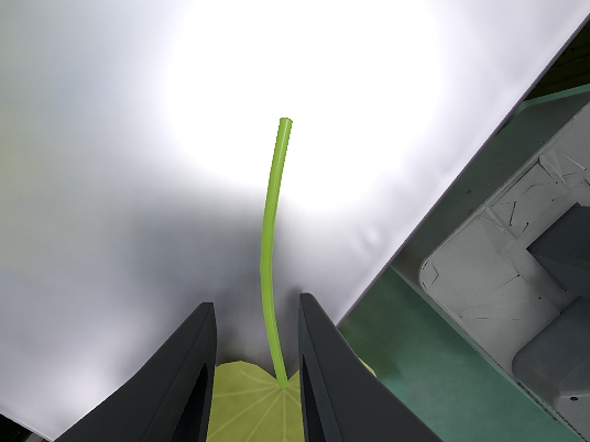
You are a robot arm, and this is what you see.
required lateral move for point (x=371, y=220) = Right.
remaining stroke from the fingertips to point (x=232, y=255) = 1.3 cm.
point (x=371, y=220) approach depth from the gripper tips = 1.8 cm.
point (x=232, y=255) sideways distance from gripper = 0.7 cm left.
